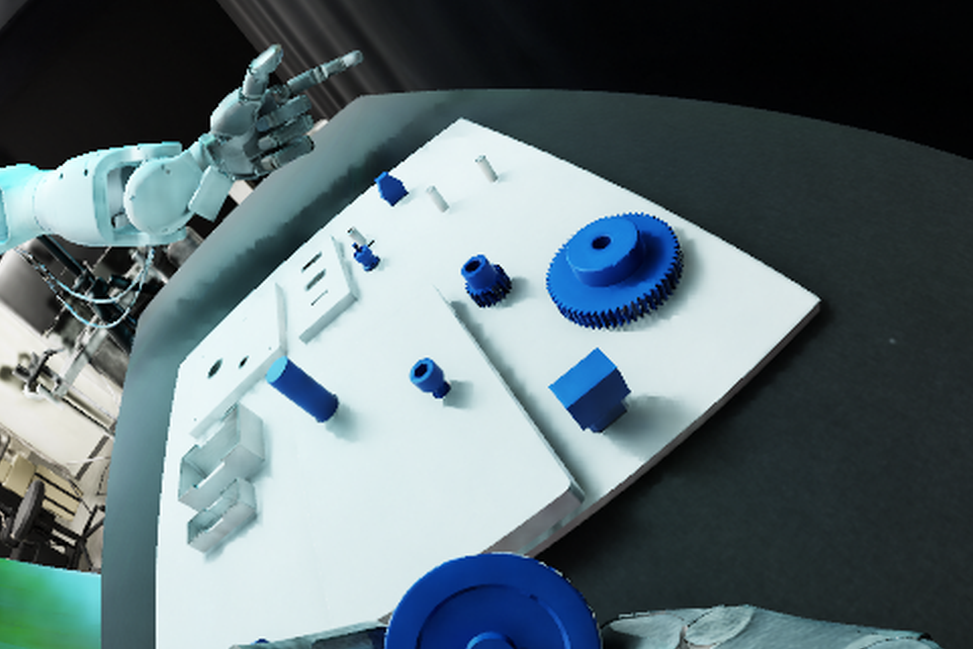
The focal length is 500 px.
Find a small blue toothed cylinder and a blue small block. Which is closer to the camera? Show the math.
Small blue toothed cylinder: pixel (482, 271), depth: about 23.8 cm
Blue small block: pixel (601, 393), depth: about 15.9 cm
Comparison: 15.9 < 23.8
Answer: blue small block
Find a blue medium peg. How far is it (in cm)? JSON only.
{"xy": [288, 371], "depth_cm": 22.0}
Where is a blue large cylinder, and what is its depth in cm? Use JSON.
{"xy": [520, 641], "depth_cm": 6.6}
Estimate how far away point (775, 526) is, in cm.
12.7
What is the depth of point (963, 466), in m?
0.100
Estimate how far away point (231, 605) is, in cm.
21.2
